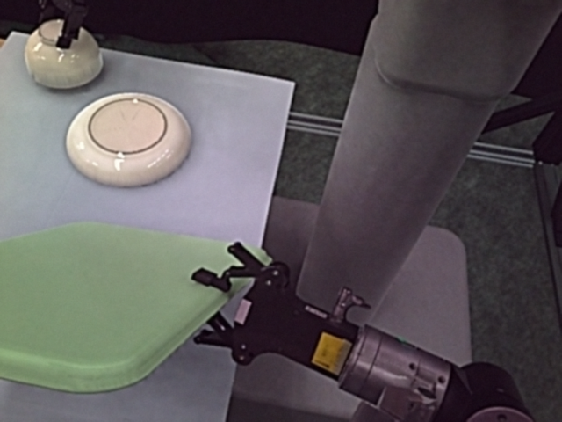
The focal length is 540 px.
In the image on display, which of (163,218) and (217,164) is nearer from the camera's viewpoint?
(163,218)

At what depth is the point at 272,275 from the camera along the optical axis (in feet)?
1.44

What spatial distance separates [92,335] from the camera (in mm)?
334

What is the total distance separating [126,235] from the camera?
24.33 inches

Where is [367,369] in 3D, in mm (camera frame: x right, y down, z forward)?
(66, 122, 414)

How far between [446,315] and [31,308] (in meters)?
0.93

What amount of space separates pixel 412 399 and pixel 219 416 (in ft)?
0.94

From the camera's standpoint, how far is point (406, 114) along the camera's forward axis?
59.9 centimetres

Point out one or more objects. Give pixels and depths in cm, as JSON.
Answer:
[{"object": "small white bowl", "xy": [57, 69], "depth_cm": 80.3}, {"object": "white plate", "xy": [125, 133], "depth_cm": 77.2}]

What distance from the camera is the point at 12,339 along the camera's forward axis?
316 mm

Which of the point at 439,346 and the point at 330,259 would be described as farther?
the point at 439,346

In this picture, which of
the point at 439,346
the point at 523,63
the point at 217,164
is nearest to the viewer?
the point at 523,63

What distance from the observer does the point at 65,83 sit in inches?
32.28

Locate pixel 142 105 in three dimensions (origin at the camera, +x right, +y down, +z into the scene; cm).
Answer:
(-20.7, -15.7, 80.7)

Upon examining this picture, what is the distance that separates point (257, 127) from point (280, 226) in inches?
15.81

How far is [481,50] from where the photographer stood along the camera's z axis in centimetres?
50.7

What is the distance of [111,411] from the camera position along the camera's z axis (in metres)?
0.58

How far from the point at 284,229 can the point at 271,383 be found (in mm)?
349
